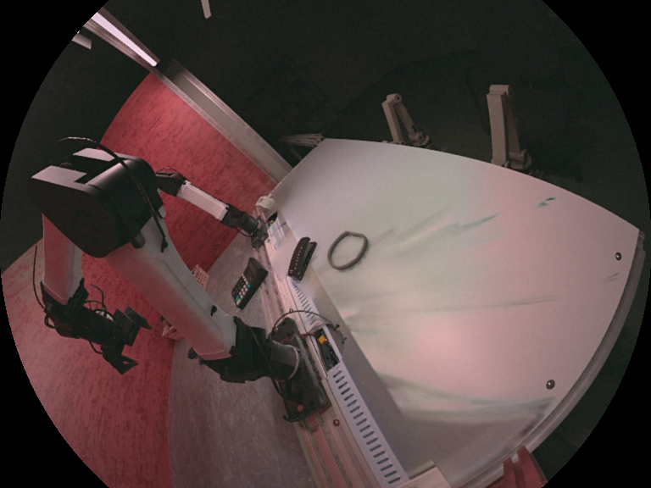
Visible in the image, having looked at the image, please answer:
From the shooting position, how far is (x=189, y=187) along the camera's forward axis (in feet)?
2.190

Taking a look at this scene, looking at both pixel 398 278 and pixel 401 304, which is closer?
pixel 401 304

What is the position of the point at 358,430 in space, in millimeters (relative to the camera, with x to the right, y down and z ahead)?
(44, 252, 227)

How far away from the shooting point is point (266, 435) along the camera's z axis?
0.988 feet

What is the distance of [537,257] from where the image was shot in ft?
0.653

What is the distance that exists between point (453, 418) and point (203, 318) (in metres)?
0.308

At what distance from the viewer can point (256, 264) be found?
0.644 metres

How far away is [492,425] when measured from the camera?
13.4 cm

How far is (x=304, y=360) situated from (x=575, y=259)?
427mm

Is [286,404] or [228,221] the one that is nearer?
[286,404]

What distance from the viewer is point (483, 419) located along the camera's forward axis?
0.146 m

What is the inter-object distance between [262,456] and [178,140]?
120.1 cm

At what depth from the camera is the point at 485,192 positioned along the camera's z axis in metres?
0.308

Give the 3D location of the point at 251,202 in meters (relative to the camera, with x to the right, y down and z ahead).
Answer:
(-0.385, -0.218, 1.110)

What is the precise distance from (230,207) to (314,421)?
0.723 m

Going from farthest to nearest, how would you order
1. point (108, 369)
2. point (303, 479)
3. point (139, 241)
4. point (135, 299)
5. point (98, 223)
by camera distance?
point (135, 299) > point (108, 369) > point (303, 479) > point (139, 241) > point (98, 223)

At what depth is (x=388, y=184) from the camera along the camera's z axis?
0.499 meters

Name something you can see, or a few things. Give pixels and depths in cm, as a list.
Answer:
- grey ring (341, 237): 48.8 cm
- black calculator (256, 278): 61.5 cm
- black stapler (297, 257): 50.5 cm
